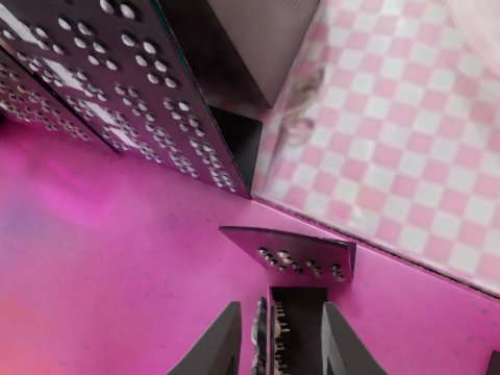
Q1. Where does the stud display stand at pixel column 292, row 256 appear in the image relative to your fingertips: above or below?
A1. above

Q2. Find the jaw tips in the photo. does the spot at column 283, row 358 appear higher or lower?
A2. lower

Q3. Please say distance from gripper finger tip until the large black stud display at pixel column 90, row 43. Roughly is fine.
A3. 13 cm

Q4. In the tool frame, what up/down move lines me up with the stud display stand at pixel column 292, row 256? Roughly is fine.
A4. 2 cm down

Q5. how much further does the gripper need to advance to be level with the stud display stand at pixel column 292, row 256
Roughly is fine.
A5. 5 cm

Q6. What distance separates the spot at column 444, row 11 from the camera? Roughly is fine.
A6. 23 cm

